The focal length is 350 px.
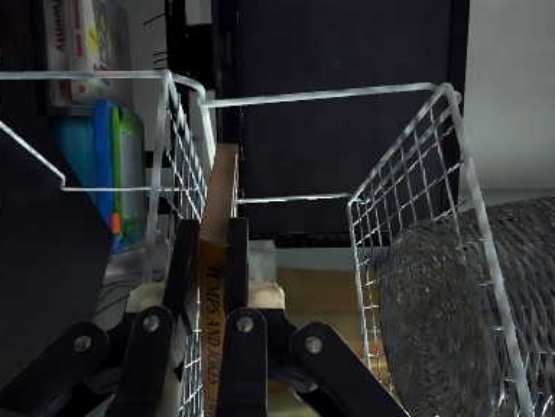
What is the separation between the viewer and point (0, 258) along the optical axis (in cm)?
32.8

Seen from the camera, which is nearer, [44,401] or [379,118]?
[44,401]

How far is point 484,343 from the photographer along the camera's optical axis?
21.8cm

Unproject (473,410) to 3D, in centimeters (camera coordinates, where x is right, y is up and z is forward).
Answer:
(12.4, -12.8, 23.1)

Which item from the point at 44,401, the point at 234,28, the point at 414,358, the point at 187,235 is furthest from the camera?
the point at 234,28

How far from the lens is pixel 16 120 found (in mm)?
354

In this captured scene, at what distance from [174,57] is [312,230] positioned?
0.535m

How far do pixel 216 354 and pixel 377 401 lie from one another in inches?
3.30

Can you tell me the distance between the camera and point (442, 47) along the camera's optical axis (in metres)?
0.884

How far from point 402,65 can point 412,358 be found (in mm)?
773

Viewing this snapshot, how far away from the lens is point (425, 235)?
0.294 meters

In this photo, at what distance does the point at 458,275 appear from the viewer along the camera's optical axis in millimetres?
246

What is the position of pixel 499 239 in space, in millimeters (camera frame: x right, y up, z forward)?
(154, -22, 255)

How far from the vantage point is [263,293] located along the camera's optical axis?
111 mm

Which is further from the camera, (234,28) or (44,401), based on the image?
(234,28)

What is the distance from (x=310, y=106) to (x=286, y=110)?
5.9cm

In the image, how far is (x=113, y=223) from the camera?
0.689 meters
